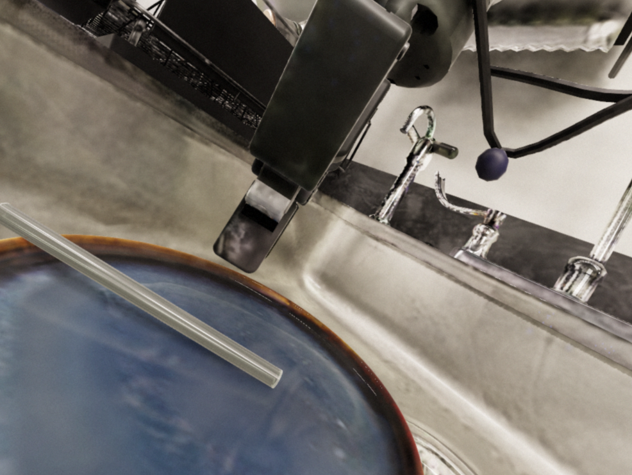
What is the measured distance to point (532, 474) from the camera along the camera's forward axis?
0.772 feet

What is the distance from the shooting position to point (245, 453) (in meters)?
0.116

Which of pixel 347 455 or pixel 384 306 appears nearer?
pixel 347 455

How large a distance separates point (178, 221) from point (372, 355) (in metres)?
0.236

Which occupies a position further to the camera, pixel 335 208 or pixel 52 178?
pixel 335 208

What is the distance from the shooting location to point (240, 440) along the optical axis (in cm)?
12.1

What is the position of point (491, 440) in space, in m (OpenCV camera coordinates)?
(0.150, 0.173, 0.257)

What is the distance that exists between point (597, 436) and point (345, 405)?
0.716 ft

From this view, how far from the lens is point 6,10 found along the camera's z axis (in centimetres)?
17.1

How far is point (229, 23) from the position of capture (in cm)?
35.5

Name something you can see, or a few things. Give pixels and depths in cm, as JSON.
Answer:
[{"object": "straw", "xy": [182, 320], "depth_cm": 15.4}]

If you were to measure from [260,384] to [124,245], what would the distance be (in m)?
0.133

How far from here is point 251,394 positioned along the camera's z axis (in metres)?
0.149

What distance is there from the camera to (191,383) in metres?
0.136

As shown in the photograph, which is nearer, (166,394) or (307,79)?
(307,79)

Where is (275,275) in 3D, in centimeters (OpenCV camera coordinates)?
(-5.1, 4.8, 38.6)

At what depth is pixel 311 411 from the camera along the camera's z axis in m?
0.159

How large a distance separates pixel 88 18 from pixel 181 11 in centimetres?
15.4
